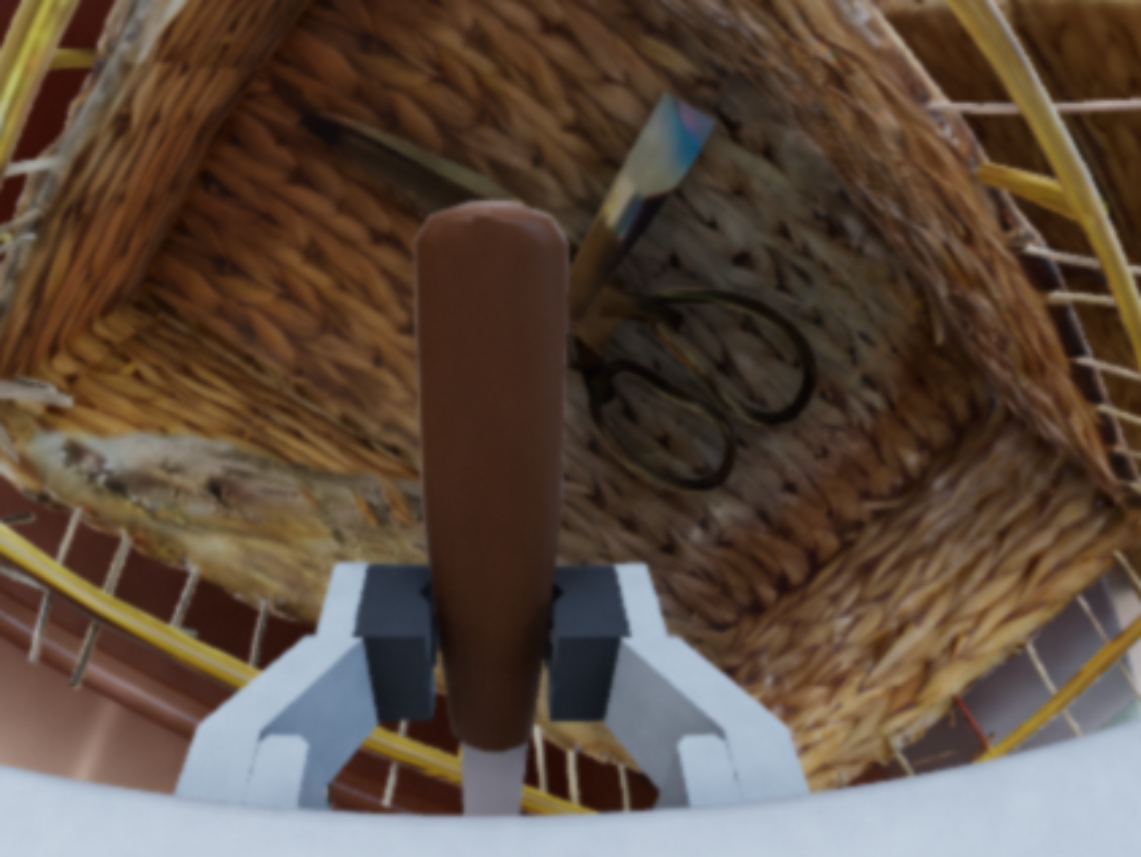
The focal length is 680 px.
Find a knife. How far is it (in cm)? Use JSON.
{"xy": [486, 310], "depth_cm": 6.8}
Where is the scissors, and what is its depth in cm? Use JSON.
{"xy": [646, 307], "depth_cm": 26.5}
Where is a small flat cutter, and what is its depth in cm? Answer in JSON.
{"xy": [621, 215], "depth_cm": 24.4}
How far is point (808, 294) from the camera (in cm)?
27.8
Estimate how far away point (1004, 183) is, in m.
0.13
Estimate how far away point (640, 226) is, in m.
0.25
